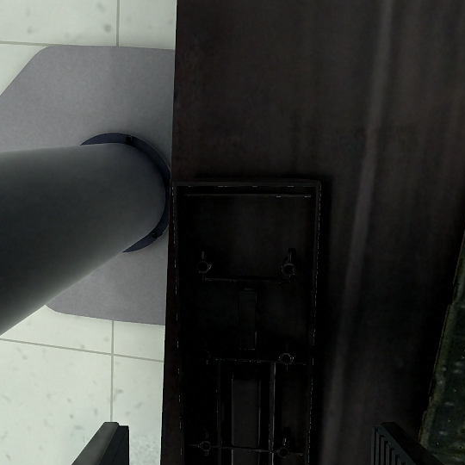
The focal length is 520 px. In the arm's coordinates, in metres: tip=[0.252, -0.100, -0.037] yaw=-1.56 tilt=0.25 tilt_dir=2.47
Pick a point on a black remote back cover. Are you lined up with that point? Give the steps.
Black remote back cover: at (250, 441)
Going straight down, the gripper lands at: (253, 411)
Gap right in the image ≈ -0.001 m
Gap up in the image ≈ -0.012 m
Image right, in the arm's axes = (cos(yaw), sin(yaw)) = (cos(-1.56), sin(-1.56)) = (0.011, -1.000)
Image up, in the arm's axes = (-sin(yaw), cos(yaw)) = (1.000, 0.011)
Move = gap right * image right + gap up * image up = -0.001 * (0.011, -1.000) + (-0.012) * (1.000, 0.011) = (-0.012, 0.001) m
Goal = tip + move = (0.252, -0.100) + (-0.012, 0.001) = (0.240, -0.099) m
Distance to move = sqrt((-0.012)^2 + 0.001^2) = 0.012 m
Lined up (within 0.02 m)? 0.012 < 0.02, so yes
